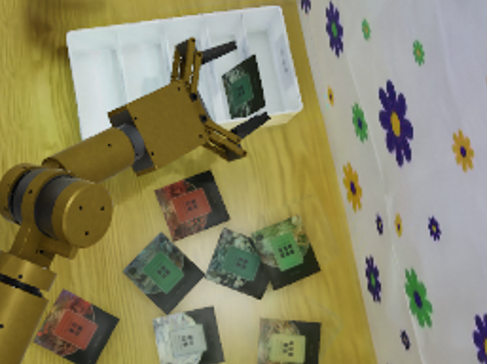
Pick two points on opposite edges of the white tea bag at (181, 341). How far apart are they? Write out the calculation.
True span ≈ 8.7 cm
Endpoints: (157, 347), (219, 334)
Span in pixels = √((219 − 157)² + (347 − 334)²) = 63 px
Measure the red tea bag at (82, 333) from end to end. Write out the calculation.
True span ≈ 8.9 cm
Endpoints: (48, 314), (105, 346)
Span in pixels = √((105 − 48)² + (346 − 314)²) = 65 px
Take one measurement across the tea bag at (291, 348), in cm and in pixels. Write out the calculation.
True span ≈ 8.8 cm
Endpoints: (258, 346), (319, 350)
Span in pixels = √((319 − 258)² + (350 − 346)²) = 61 px
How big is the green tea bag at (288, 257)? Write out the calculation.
True span ≈ 8.6 cm
Endpoints: (274, 223), (297, 280)
Span in pixels = √((297 − 274)² + (280 − 223)²) = 61 px
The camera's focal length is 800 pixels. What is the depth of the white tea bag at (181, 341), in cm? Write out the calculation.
Distance = focal length × true span ÷ span in pixels = 800 × 8.7 ÷ 63 = 110.5 cm
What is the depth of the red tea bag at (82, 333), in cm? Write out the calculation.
Distance = focal length × true span ÷ span in pixels = 800 × 8.9 ÷ 65 = 109.5 cm
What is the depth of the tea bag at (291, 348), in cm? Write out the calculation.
Distance = focal length × true span ÷ span in pixels = 800 × 8.8 ÷ 61 = 115.4 cm
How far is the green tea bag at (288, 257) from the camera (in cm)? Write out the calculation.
Distance = focal length × true span ÷ span in pixels = 800 × 8.6 ÷ 61 = 112.8 cm
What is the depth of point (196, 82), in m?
0.97
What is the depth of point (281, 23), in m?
1.15
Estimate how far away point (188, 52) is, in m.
0.97
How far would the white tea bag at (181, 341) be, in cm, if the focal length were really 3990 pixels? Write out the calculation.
Distance = focal length × true span ÷ span in pixels = 3990 × 8.7 ÷ 63 = 551.0 cm
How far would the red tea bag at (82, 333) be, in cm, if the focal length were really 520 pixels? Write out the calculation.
Distance = focal length × true span ÷ span in pixels = 520 × 8.9 ÷ 65 = 71.2 cm
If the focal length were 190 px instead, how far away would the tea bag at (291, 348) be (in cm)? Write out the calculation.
Distance = focal length × true span ÷ span in pixels = 190 × 8.8 ÷ 61 = 27.4 cm
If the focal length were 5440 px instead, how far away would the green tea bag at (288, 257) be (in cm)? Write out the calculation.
Distance = focal length × true span ÷ span in pixels = 5440 × 8.6 ÷ 61 = 767.0 cm
